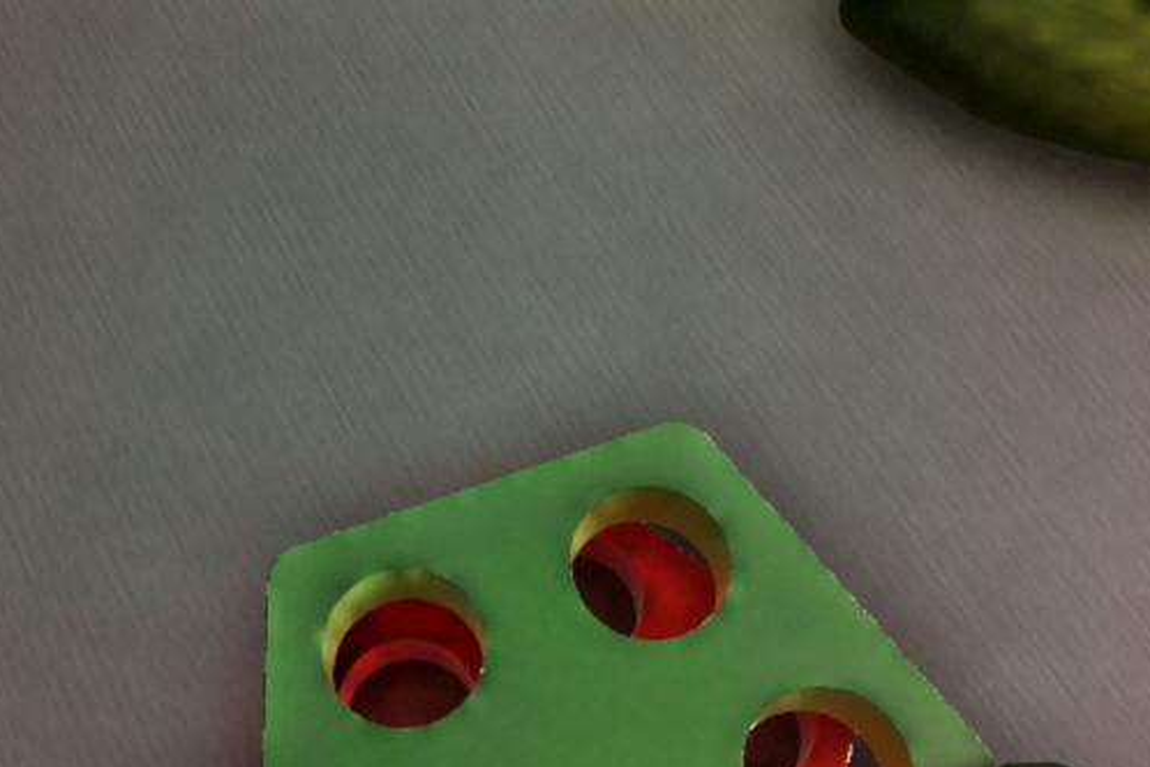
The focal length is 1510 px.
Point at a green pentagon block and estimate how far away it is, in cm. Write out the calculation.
Pixel: (578, 708)
Edges: (265, 627), (879, 627)
Size in pixels = 879 − 265 = 614 px
Physical size ≈ 4.4 cm
Distance from the camera = focal length × physical size / size in pixels = 1510 × 4.4 / 614 = 10.8 cm
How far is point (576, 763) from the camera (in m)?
0.106
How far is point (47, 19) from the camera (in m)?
0.177
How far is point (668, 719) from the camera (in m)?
0.107
